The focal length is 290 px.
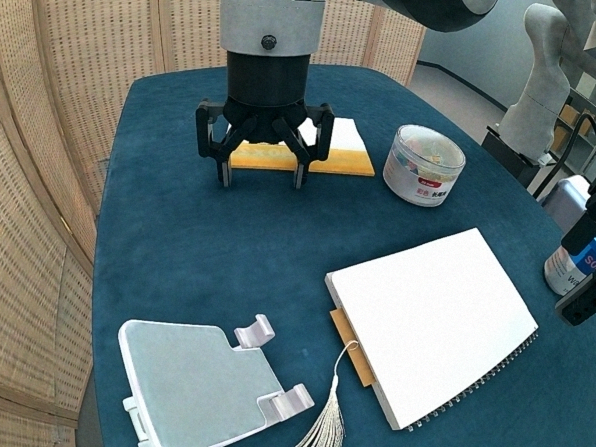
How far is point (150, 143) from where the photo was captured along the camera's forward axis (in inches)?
15.07

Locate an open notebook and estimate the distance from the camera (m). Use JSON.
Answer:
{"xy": [432, 347], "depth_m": 0.208}

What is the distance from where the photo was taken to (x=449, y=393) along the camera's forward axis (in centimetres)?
18.1

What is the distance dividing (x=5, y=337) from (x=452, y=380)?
2.731 ft

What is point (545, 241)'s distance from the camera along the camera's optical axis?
1.144 feet

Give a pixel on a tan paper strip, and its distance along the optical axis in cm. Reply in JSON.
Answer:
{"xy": [361, 370], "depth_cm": 19.8}

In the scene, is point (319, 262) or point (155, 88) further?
point (155, 88)

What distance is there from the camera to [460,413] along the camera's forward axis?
0.182 m

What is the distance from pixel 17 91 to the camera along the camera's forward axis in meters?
0.398

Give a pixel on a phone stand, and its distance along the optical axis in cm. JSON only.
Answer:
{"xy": [204, 411], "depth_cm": 10.3}

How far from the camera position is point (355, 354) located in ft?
0.677

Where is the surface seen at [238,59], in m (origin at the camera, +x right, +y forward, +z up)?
(-0.048, 0.203, 0.132)

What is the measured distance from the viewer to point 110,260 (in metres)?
0.244

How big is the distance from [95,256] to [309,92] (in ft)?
1.669

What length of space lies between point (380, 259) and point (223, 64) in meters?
1.058

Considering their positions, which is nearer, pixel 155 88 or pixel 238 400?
pixel 238 400

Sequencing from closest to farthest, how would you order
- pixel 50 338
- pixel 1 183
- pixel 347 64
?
pixel 1 183, pixel 50 338, pixel 347 64

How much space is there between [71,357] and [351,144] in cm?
97.4

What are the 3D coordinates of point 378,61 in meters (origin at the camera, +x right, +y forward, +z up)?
(0.432, 1.343, 0.872)

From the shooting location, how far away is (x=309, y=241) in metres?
0.294
